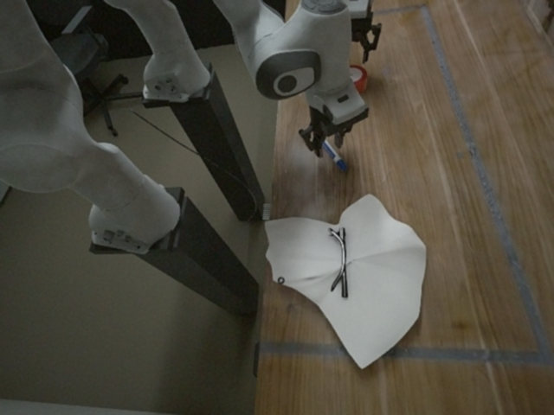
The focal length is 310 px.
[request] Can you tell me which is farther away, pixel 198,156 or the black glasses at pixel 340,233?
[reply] pixel 198,156
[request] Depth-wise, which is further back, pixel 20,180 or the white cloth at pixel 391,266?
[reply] white cloth at pixel 391,266
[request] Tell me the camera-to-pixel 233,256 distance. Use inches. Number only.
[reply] 45.1
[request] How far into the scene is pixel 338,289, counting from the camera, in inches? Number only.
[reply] 22.6
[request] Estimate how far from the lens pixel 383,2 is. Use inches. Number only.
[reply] 41.6
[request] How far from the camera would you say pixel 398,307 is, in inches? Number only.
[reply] 21.4
